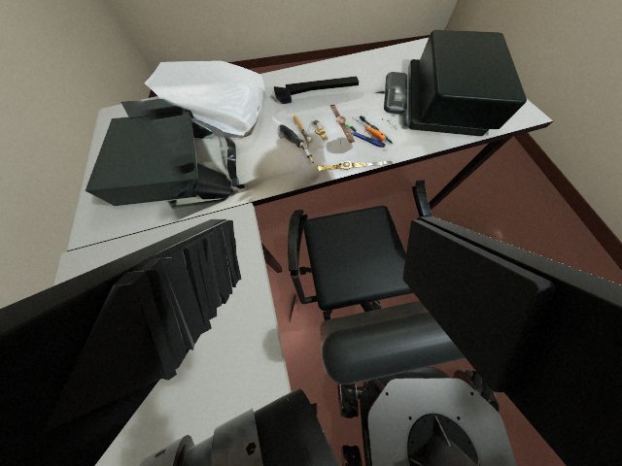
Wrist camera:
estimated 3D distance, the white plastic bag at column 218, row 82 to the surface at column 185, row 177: 37.7 cm
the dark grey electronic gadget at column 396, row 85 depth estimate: 80.4 cm
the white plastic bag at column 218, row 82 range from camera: 67.4 cm
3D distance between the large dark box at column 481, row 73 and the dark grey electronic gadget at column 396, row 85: 28.5 cm
